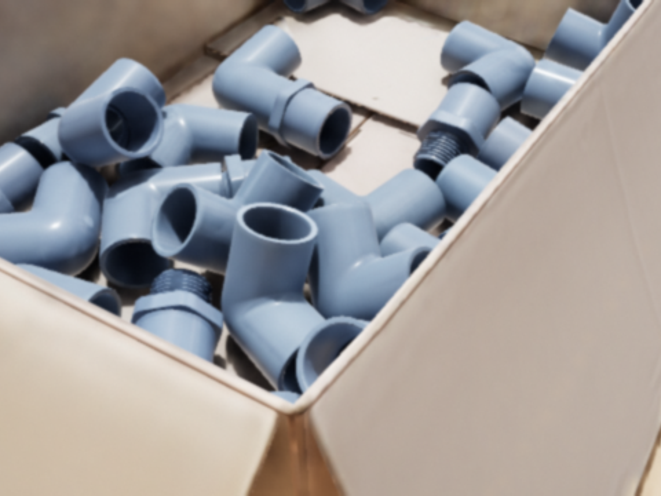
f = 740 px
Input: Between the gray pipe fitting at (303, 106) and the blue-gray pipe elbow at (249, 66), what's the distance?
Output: about 0.040 m
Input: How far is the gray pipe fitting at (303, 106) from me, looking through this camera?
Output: about 0.317 m
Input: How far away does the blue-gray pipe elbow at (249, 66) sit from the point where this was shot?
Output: about 0.338 m
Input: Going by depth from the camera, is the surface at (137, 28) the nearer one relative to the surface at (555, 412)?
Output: no
